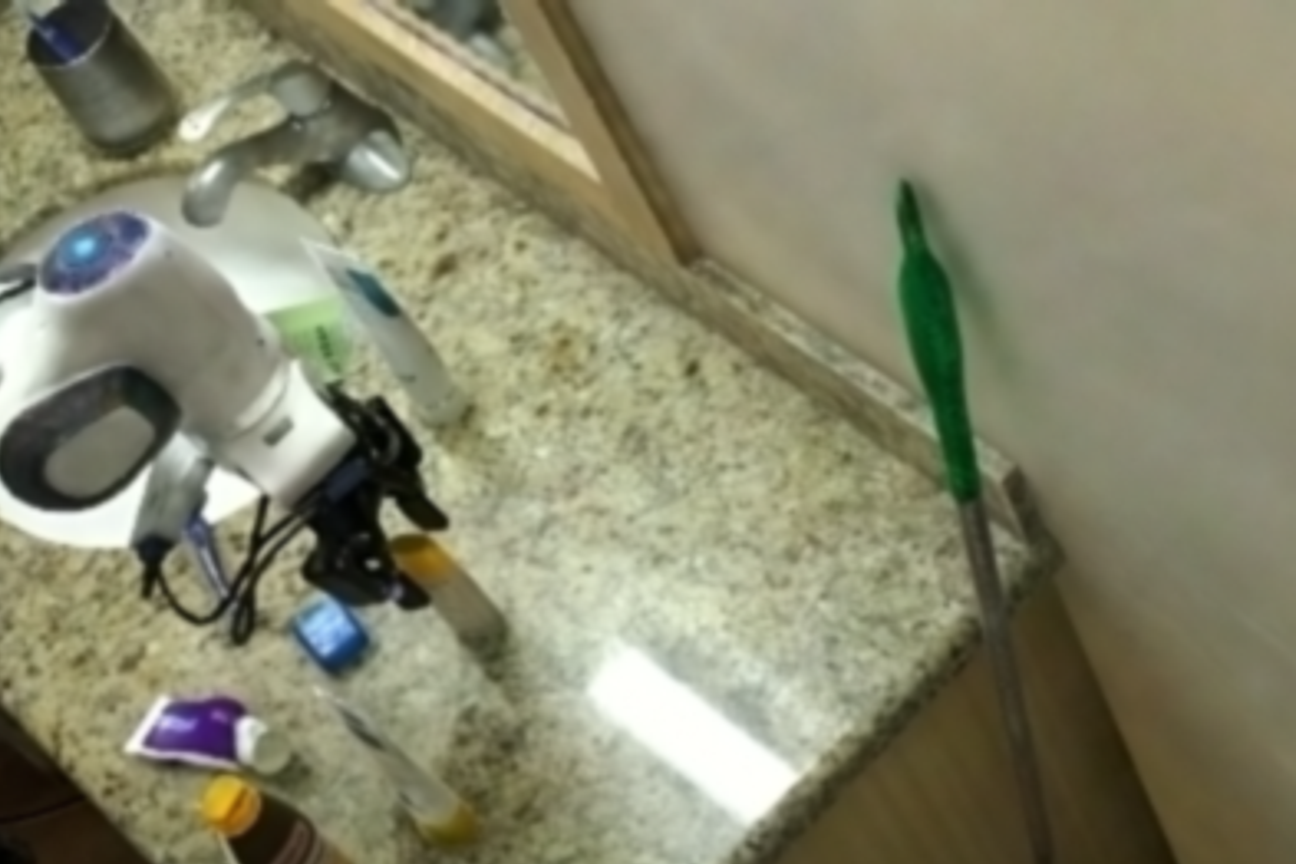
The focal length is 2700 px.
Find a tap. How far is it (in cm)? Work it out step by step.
Position in the image: (347, 120)
Endpoints: (205, 160), (395, 124)
Apparent size = √((395 - 205)² + (160 - 124)²) = 193 px
Physical size ≈ 16.0 cm
Distance from the camera = focal length × physical size / apparent size = 2700 × 16.0 / 193 = 223.8 cm
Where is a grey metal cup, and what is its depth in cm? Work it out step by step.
Position in the image: (133, 93)
Endpoints: (59, 103), (140, 42)
Apparent size = √((140 - 59)² + (103 - 42)²) = 101 px
Physical size ≈ 8.3 cm
Distance from the camera = focal length × physical size / apparent size = 2700 × 8.3 / 101 = 221.9 cm
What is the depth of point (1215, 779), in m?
1.935
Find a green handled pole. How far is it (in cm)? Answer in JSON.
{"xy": [925, 285], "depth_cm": 149.9}
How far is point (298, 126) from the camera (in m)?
2.133
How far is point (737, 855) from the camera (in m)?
1.730
